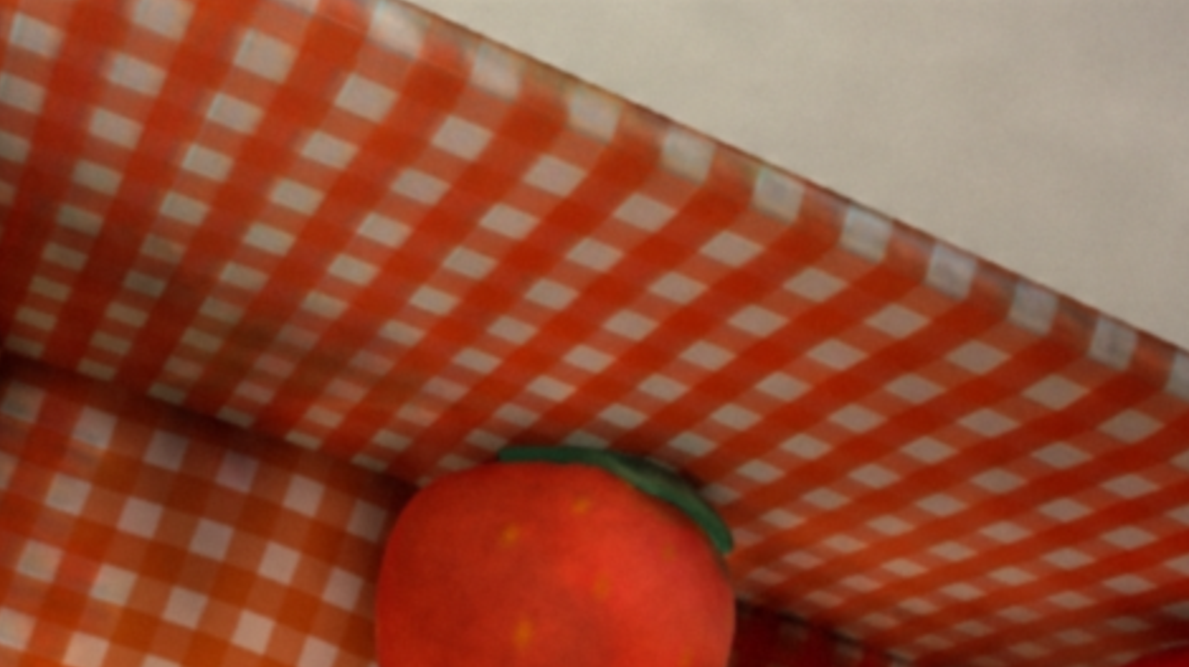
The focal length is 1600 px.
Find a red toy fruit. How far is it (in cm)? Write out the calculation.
Position in the image: (505, 622)
Edge pixels: (375, 644), (730, 644)
Size in the image = 730 - 375 = 355 px
True size: about 4.6 cm
Depth = focal length * true size / size in the image = 1600 * 4.6 / 355 = 20.7 cm
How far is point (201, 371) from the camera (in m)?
0.223
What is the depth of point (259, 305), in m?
0.201
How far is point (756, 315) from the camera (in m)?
0.180
